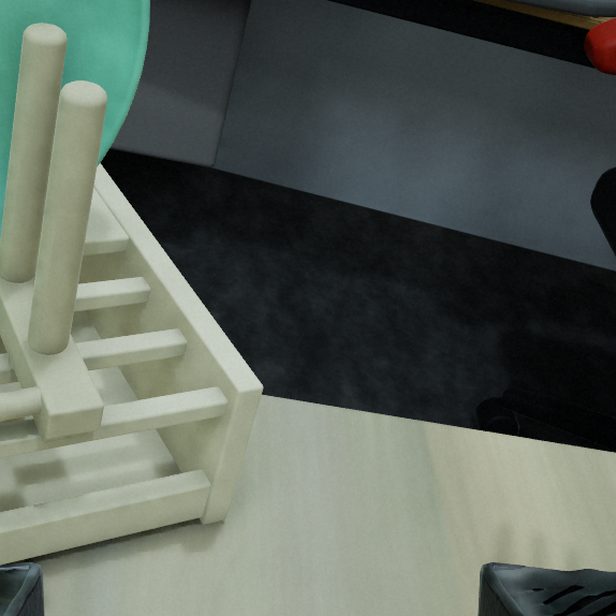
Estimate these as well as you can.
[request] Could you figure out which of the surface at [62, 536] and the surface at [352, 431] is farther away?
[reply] the surface at [352, 431]
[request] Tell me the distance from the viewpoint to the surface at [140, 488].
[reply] 270 mm
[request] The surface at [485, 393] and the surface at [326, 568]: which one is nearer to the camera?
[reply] the surface at [326, 568]
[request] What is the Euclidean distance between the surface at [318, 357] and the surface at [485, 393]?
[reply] 279 mm
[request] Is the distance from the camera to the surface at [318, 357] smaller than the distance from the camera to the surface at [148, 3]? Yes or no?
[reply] no
